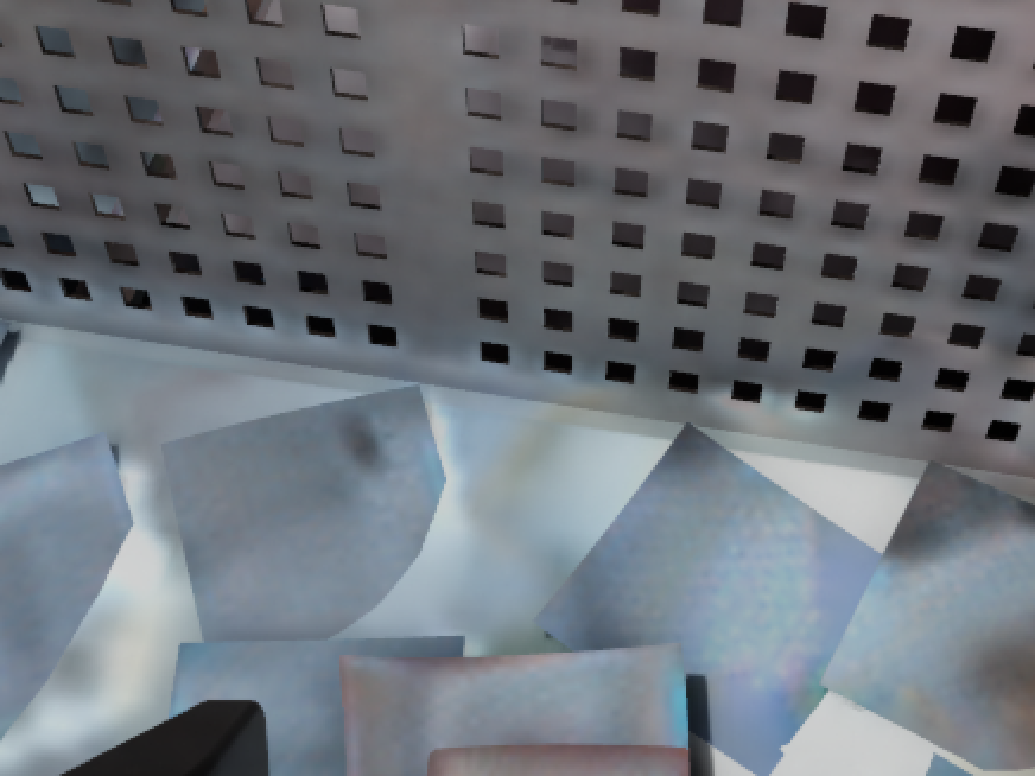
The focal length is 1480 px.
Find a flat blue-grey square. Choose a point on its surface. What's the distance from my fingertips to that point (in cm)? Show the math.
Where the fingertips would meet: pixel (712, 772), depth ≈ 10.9 cm
Flat blue-grey square: pixel (713, 563), depth ≈ 27.2 cm
Ahead = object depth − fingertip depth = 27.2 − 10.9 = 16.3 cm
Right of the fingertips ≈ 0.8 cm
Down from the fingertips ≈ 0.0 cm
Distance = √(ahead² + right² + down²) = √(16.3² + 0.8² + 0.0²) = 16.3 cm
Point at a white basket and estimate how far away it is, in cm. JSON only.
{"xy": [487, 577], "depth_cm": 27.3}
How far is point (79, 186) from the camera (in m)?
0.264
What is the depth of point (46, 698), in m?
0.261
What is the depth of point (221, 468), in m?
0.276
